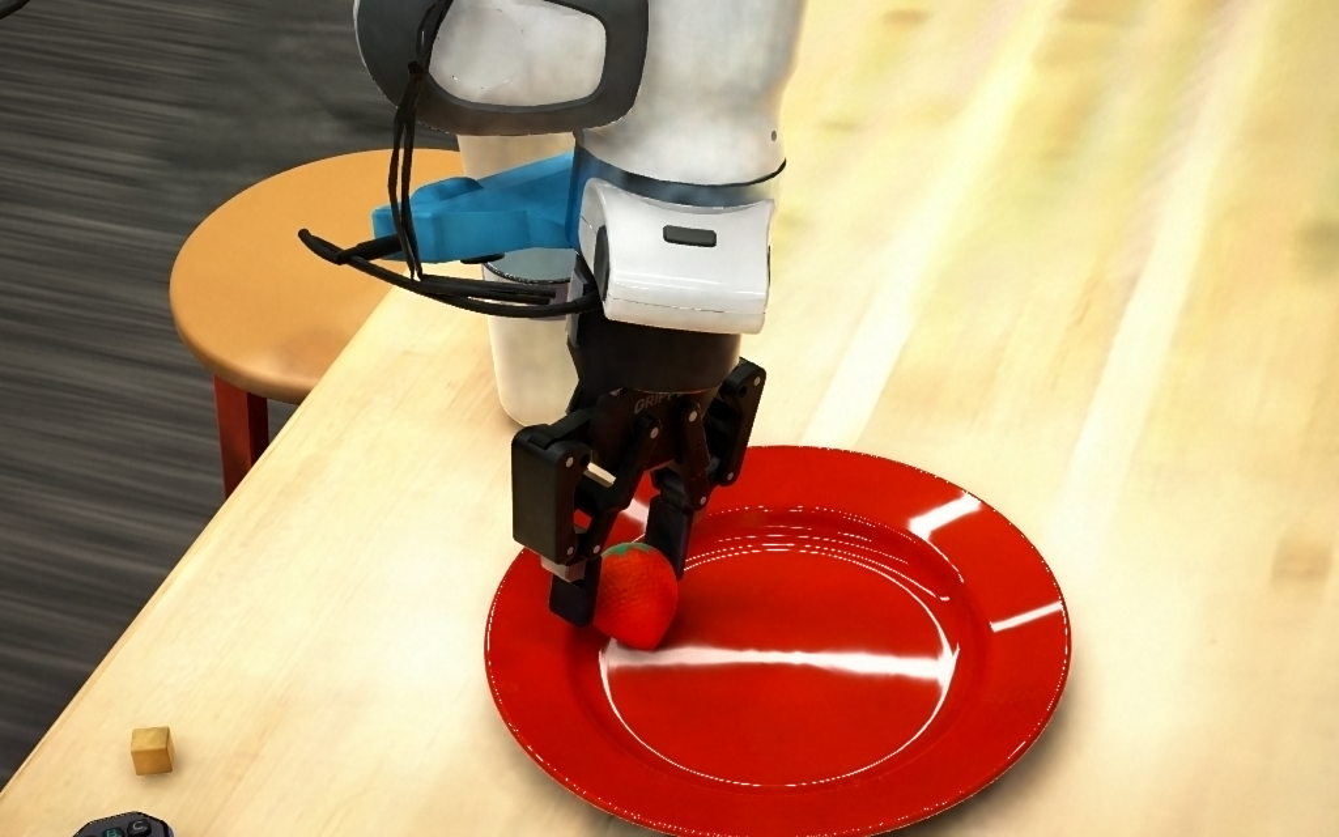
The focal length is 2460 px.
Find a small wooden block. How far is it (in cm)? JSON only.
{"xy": [149, 742], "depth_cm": 106.1}
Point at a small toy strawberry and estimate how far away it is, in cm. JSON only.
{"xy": [633, 569], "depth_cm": 109.5}
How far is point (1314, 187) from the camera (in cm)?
139.7
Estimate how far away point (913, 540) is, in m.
1.147
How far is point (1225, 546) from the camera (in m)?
1.155
